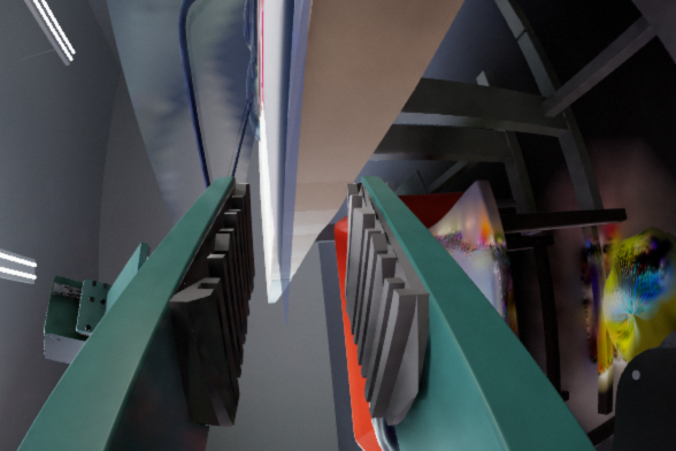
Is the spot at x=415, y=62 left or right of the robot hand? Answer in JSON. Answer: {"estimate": "right"}
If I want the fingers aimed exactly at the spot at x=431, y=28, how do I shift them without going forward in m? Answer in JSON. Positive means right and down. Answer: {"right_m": 0.034, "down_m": -0.048}
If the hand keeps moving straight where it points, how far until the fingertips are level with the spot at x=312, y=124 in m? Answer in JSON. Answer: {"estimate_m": 0.051}
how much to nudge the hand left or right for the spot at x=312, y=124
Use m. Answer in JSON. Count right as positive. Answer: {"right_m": 0.005}
